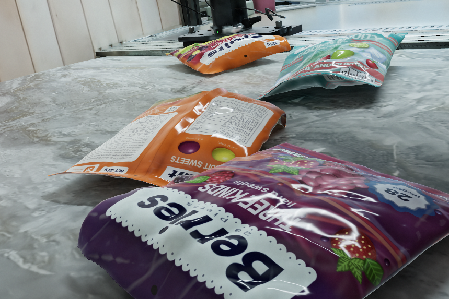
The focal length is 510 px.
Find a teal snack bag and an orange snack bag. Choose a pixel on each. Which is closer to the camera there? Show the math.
Teal snack bag: pixel (358, 60), depth ~ 44.6 cm
Orange snack bag: pixel (240, 119), depth ~ 34.7 cm
Compare the depths: 34.7 < 44.6
Closer: orange snack bag
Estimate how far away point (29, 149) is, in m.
0.440
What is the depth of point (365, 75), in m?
0.431
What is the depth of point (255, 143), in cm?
32.8
